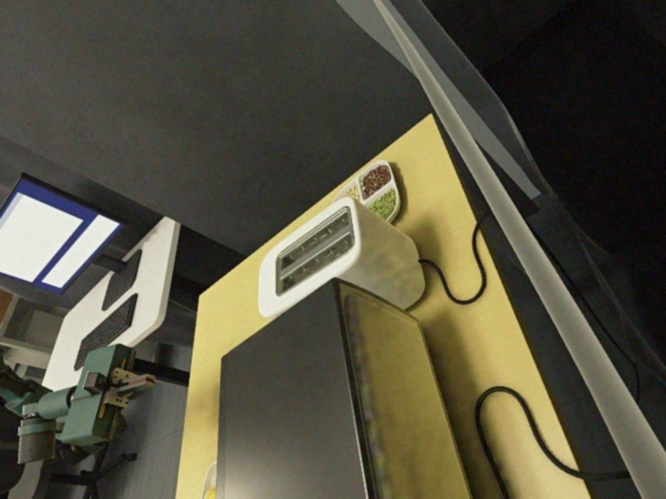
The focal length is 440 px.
How far is the monitor at pixel x=34, y=255 from me, looking through this camera?
Options: 5.0 feet | 10.8 feet
5.0 feet
What's the range from the camera to the keyboard at pixel x=100, y=334?
Options: 4.9 feet | 2.8 feet | 1.6 feet | 0.9 feet
4.9 feet
How far does point x=118, y=270 lie from the point of view of this shot?
Options: 1.2 feet | 5.4 feet | 2.5 feet | 11.5 feet
5.4 feet
I'd like to know the distance between point x=135, y=47 and point x=324, y=188.
Options: 3.9 feet | 1.9 feet | 2.7 feet
1.9 feet
Find the distance between point x=324, y=188 and the camera.
Options: 1.9 feet | 0.9 feet | 9.1 feet | 4.2 feet
4.2 feet
What depth does the camera see point x=303, y=150 at?
Options: 36.3 feet | 8.1 feet | 17.2 feet | 3.8 feet
3.8 feet
